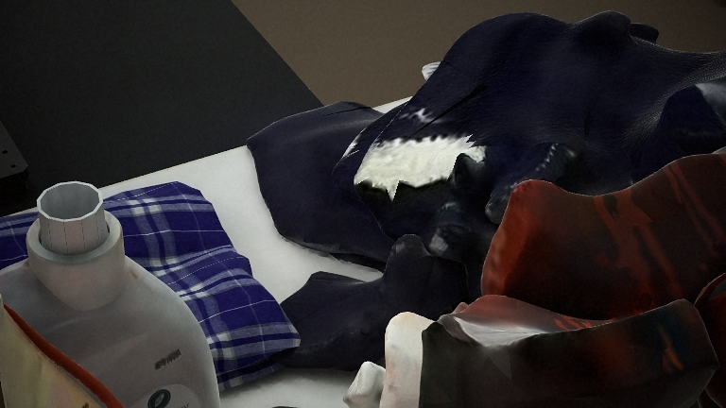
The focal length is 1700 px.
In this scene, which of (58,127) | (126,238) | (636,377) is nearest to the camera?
(636,377)

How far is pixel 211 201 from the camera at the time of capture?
151.7cm

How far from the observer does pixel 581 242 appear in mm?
1106

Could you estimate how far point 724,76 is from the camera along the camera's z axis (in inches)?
53.43

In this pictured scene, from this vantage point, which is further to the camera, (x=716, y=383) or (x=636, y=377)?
(x=716, y=383)

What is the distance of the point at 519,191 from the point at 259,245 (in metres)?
0.418

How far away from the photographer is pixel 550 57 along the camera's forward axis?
1.452m

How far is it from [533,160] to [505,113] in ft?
0.233

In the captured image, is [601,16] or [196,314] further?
[601,16]

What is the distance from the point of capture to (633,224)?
111.0 cm

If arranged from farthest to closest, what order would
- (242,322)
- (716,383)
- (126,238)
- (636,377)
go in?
(126,238) > (242,322) > (716,383) > (636,377)

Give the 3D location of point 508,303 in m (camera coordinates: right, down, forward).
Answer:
(0.093, 0.064, 1.096)

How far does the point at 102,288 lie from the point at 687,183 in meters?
0.392

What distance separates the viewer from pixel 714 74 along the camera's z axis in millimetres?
1421

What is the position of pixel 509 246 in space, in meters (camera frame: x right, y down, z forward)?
(0.095, 0.028, 1.104)

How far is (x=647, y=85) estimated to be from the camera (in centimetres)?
145.3

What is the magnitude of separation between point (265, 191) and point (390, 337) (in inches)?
16.97

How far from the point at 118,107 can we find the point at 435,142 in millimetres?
438

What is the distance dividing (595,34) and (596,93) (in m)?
0.068

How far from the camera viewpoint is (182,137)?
1665 millimetres

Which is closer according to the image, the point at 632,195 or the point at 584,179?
the point at 632,195

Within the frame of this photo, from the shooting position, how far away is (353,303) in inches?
52.79

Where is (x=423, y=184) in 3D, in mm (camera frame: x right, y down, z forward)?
(49, -16, 1368)
